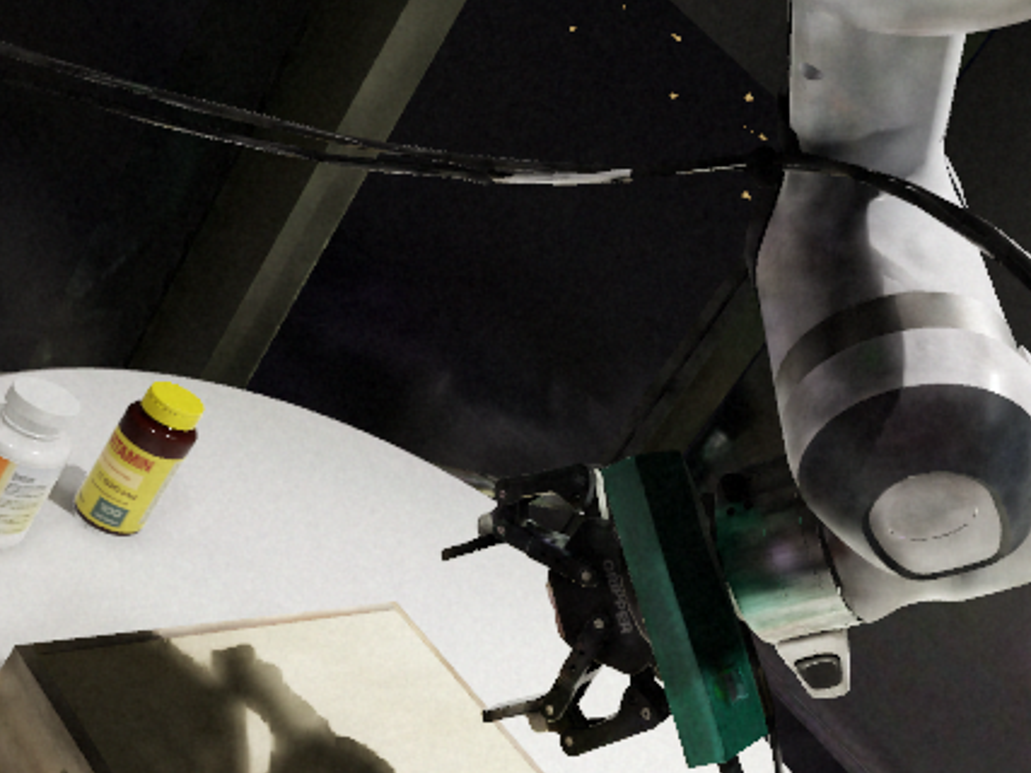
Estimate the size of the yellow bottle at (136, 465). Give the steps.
True span: about 9.1 cm
Opposite edges: (99, 528), (162, 422)
Span in pixels = sqrt((162 - 99)^2 + (528 - 422)^2) = 123 px
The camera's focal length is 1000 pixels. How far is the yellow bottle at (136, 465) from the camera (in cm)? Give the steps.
Distance = focal length * true span / span in pixels = 1000 * 9.1 / 123 = 74.0 cm
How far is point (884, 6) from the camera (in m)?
0.228
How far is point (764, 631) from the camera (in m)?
0.475
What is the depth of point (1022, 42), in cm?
156.8
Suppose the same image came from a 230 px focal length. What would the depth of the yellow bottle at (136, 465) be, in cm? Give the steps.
Distance = focal length * true span / span in pixels = 230 * 9.1 / 123 = 17.0 cm
